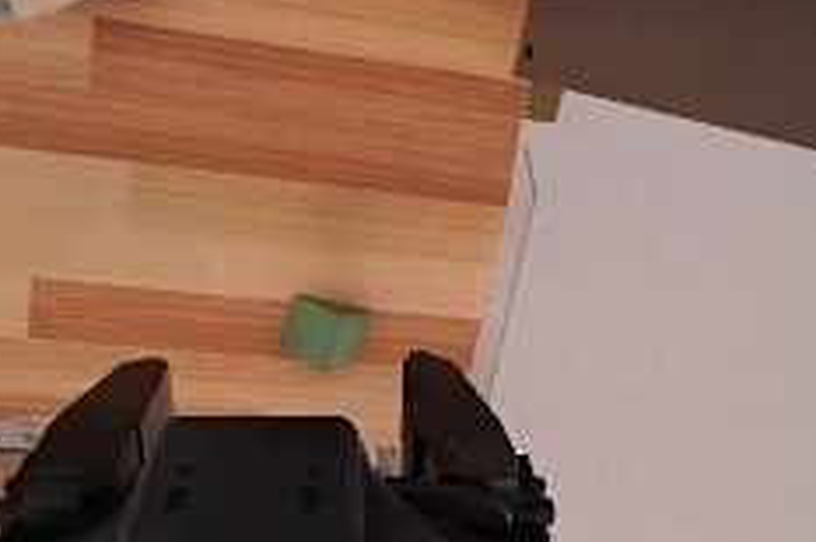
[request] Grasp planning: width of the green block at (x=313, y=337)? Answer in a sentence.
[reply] Width-wise, the green block at (x=313, y=337) comes in at 37 millimeters.
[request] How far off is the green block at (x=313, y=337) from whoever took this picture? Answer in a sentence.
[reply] Along the camera's viewing axis, the green block at (x=313, y=337) is 374 millimeters out.
